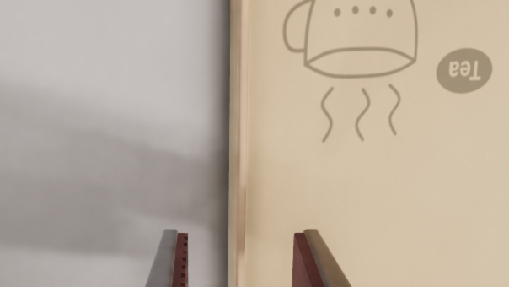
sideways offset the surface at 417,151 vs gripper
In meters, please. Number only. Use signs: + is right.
0.074
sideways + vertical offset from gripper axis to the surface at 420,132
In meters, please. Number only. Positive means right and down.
(0.075, -0.021)
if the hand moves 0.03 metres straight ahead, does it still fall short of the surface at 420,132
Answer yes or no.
Yes
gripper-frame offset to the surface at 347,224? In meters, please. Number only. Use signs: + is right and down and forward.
(0.044, 0.010, 0.049)
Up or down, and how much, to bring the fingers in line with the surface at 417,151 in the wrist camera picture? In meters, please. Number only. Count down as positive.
-0.013
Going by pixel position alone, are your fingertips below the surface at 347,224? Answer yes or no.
Yes
